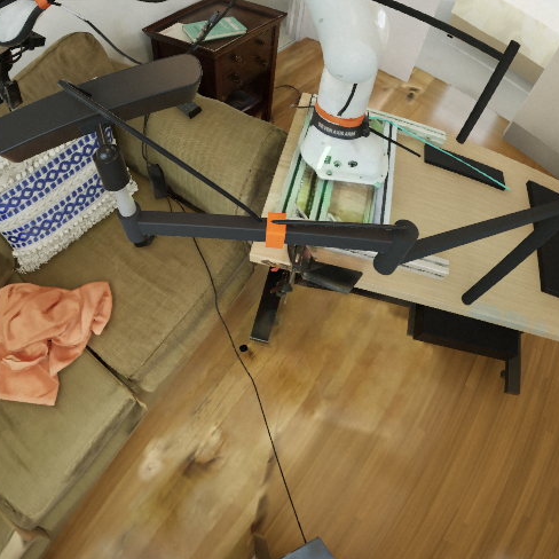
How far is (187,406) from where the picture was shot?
1341mm

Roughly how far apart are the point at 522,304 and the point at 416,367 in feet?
2.338

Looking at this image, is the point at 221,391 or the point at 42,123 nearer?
the point at 42,123

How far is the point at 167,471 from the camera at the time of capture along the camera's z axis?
1.225 m

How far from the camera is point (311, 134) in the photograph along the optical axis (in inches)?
33.21

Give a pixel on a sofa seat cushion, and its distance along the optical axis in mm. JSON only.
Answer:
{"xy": [25, 459], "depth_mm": 797}

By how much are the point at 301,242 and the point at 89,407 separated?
32.32 inches

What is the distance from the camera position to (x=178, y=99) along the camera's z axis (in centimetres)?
27.9

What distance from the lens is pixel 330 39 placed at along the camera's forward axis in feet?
1.802

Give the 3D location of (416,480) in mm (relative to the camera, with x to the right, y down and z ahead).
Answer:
(524, 775, 1264)

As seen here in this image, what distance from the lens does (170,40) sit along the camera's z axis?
1.312m

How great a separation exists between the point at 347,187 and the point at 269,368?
787 millimetres

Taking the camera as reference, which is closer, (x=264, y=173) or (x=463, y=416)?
(x=264, y=173)

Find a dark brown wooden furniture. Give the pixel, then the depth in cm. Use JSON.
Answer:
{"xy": [264, 40], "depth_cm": 149.0}

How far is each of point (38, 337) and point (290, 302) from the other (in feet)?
3.195

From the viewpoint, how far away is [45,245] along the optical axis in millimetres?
1010

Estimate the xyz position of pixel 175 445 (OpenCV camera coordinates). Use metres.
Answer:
(-0.385, 0.601, 1.272)

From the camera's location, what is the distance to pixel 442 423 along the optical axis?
1.372 m

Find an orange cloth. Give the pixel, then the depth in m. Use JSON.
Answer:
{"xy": [85, 306], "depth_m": 0.977}

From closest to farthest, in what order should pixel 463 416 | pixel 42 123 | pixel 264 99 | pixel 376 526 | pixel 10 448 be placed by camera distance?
pixel 42 123 < pixel 10 448 < pixel 376 526 < pixel 463 416 < pixel 264 99
